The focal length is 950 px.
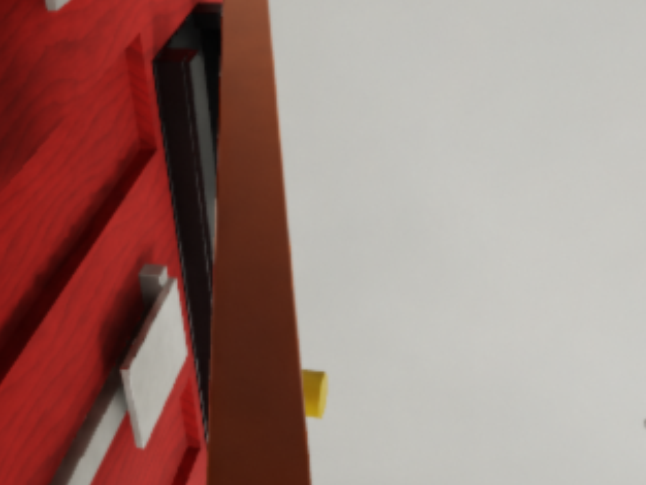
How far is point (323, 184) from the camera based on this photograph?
2.007ft

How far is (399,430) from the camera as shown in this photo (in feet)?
2.602

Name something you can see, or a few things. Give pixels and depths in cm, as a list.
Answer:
- plate (259, 356): 5.2 cm

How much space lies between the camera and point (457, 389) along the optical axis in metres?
0.739

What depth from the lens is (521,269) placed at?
0.636 meters

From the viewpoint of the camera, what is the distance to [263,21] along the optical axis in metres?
0.097

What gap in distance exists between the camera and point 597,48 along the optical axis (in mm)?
513

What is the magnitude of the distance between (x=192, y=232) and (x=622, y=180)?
0.358 metres

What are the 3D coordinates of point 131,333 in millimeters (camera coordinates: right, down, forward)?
(-52, 25, 252)

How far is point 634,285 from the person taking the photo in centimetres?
62.9

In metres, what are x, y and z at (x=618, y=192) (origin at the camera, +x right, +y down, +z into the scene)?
(0.169, -0.028, 0.578)

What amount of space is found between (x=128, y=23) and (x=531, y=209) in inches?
15.87

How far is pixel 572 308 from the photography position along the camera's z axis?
65.4 cm
